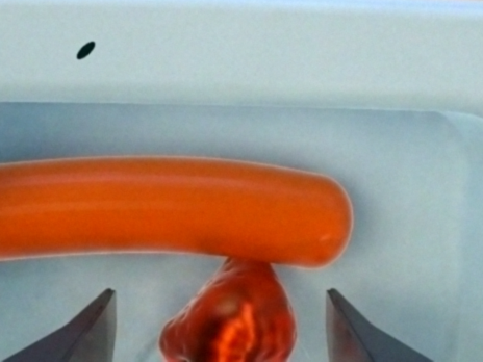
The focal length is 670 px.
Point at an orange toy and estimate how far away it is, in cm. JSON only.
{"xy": [296, 231], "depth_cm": 18.0}
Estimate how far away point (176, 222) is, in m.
0.179
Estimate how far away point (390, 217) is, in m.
0.209
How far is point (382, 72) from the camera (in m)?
0.141
